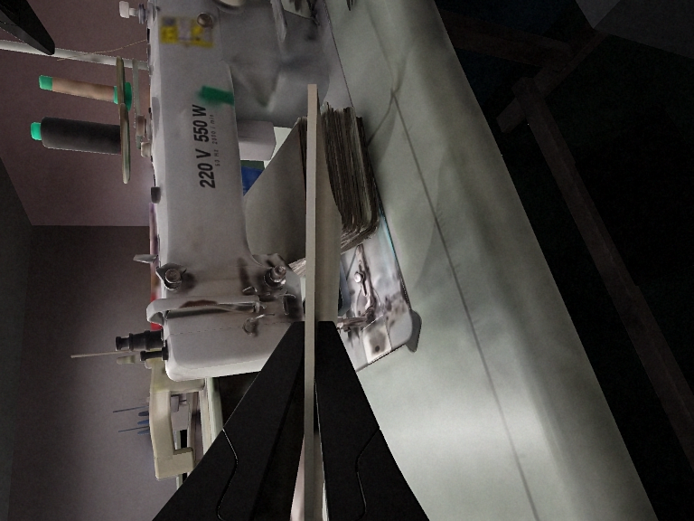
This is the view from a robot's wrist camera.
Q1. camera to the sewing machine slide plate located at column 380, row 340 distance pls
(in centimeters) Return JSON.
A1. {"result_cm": 49}

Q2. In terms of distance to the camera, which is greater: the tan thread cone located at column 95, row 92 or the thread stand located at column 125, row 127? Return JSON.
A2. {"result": "tan thread cone"}

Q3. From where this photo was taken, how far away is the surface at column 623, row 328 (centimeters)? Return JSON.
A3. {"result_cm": 98}

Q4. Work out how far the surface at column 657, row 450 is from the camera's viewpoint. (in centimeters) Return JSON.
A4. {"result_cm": 92}

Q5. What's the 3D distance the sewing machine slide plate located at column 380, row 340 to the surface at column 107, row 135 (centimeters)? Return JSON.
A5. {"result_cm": 54}

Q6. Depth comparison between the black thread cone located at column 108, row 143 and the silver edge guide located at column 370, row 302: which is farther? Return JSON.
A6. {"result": "black thread cone"}

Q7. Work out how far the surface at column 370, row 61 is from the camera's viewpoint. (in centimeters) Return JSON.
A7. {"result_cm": 49}

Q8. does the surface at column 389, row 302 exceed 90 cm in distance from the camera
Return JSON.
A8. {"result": false}

